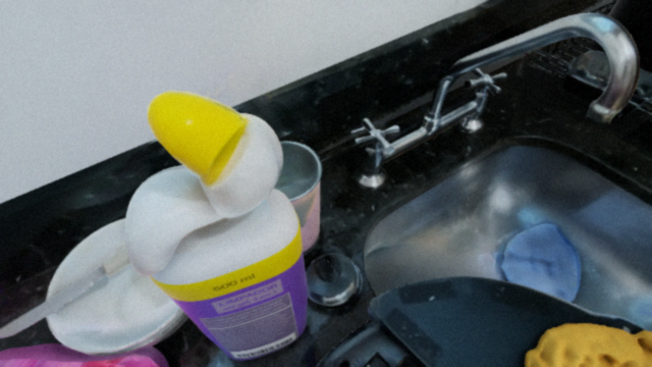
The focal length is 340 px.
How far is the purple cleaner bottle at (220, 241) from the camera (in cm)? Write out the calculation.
Physical span ~ 8.8 cm
Edges: (131, 263), (299, 223)
Apparent span = sqrt((299 - 131)**2 + (263 - 223)**2) = 173 px
Depth = focal length * physical span / apparent span = 340 * 8.8 / 173 = 17.3 cm
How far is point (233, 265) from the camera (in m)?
0.184
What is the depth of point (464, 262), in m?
0.539
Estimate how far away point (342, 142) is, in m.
0.487
